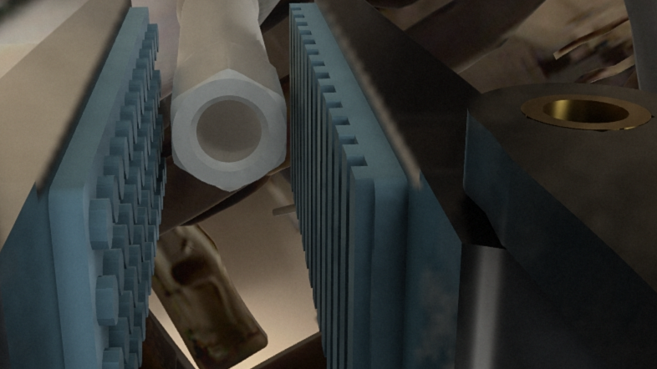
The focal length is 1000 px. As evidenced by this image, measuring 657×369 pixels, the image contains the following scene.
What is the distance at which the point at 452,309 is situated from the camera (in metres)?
0.047

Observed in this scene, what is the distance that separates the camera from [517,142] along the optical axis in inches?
1.73

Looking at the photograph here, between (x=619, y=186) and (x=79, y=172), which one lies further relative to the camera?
(x=79, y=172)

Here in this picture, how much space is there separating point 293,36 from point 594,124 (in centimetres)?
6.4

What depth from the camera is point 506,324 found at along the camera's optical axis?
0.150 ft

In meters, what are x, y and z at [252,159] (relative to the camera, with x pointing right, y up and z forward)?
(-0.008, 0.003, 0.101)

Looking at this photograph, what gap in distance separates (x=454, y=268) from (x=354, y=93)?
0.104 ft

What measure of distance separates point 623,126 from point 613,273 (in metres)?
0.015

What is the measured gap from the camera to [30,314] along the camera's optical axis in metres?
0.050

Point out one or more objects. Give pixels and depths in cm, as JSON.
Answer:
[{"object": "grey box spanner", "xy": [241, 93], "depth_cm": 9.8}]

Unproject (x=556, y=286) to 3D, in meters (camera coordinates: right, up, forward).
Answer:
(0.009, -0.004, 0.038)

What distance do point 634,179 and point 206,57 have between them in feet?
0.238

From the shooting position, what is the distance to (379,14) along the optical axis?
0.101 m

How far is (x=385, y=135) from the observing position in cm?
6.6

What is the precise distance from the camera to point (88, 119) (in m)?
0.069

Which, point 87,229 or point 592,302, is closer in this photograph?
point 592,302

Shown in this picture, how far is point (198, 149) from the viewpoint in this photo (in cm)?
10.0
